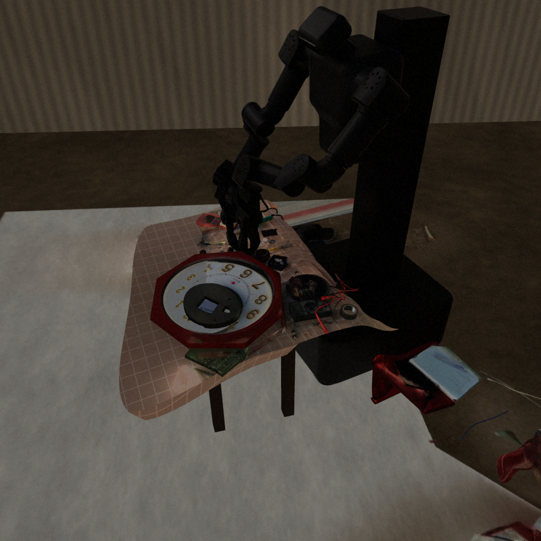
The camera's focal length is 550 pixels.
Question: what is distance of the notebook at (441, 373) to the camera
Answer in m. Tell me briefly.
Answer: About 1.87 m.

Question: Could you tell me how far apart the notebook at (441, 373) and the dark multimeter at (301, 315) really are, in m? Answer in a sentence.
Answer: It comes to 0.54 m.

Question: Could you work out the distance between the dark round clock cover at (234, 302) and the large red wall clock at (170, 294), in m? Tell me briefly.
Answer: Roughly 0.22 m.

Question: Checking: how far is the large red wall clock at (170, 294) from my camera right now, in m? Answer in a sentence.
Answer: It's 1.79 m away.

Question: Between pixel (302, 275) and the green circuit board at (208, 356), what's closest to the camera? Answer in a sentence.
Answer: It's the green circuit board at (208, 356).

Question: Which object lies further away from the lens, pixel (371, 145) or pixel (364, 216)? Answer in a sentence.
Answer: Pixel (364, 216) is further.

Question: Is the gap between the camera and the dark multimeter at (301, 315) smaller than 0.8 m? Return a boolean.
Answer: False

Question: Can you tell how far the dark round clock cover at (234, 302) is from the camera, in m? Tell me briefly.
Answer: 1.73 m or so.

